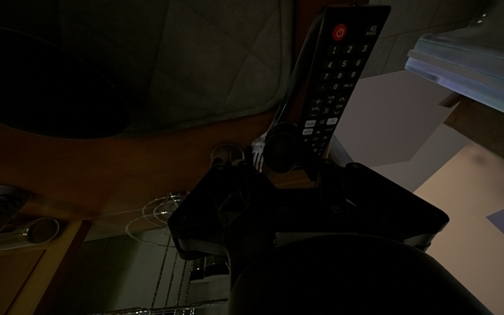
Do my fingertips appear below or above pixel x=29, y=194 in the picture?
above
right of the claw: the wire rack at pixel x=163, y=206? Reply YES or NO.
NO
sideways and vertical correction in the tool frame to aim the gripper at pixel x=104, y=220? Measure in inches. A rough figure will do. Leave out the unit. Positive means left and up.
+13, -7
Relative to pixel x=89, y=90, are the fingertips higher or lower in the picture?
lower
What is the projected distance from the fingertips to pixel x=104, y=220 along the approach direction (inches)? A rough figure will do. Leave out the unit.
3
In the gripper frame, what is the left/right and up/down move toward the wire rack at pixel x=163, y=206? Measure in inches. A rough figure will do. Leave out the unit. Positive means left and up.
+6, -3
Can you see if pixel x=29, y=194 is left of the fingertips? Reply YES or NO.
YES
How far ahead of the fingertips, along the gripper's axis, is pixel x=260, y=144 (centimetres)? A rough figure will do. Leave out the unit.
3
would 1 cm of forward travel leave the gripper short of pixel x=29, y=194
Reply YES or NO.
YES
